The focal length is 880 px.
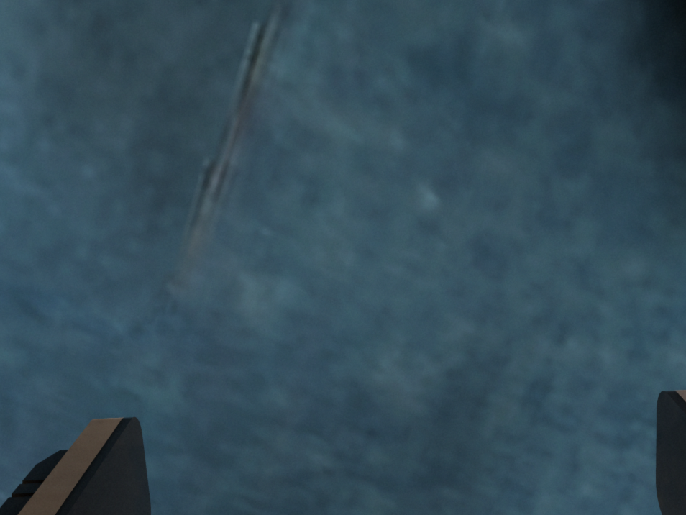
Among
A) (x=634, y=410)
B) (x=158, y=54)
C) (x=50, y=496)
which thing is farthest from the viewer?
(x=634, y=410)

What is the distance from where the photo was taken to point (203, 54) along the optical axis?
8.04 inches

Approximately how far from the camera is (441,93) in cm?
20.6

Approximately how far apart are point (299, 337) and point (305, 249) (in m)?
0.02

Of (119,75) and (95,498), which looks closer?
(95,498)

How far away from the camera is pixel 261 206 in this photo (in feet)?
0.71

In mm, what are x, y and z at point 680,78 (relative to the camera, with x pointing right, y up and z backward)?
(79, 42, -204)

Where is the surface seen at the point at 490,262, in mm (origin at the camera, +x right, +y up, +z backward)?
(37, -1, -220)

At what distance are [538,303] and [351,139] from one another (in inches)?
2.51

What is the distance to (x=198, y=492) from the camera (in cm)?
24.5

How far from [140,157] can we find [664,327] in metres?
0.14

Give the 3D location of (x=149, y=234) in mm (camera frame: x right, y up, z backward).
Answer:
(-48, 6, -219)

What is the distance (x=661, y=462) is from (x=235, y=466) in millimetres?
131

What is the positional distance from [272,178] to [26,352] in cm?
8.1

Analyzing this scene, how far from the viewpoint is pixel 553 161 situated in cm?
21.1

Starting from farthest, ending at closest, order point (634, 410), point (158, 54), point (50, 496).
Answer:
1. point (634, 410)
2. point (158, 54)
3. point (50, 496)

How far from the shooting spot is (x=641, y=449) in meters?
0.24

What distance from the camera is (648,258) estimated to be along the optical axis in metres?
0.22

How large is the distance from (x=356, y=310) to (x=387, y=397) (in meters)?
0.03

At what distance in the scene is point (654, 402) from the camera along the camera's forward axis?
233 millimetres

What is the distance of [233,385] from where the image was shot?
0.765 ft

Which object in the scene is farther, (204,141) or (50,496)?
(204,141)
